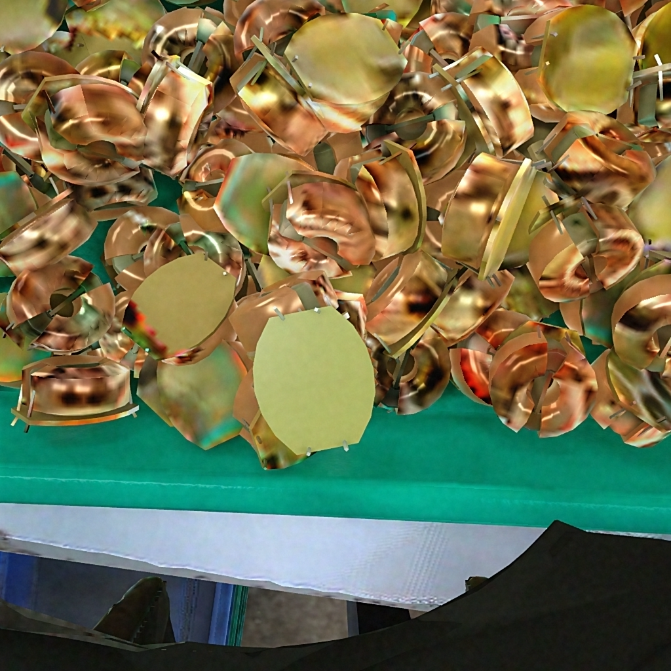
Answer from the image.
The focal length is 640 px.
Guess how far the coil at pixel (297, 381) is from the lens. (in inches)
Roughly 5.9 inches from the viewpoint.
I need the width of the coil at pixel (297, 381). (in inches)
Best guess: 1.1 inches.
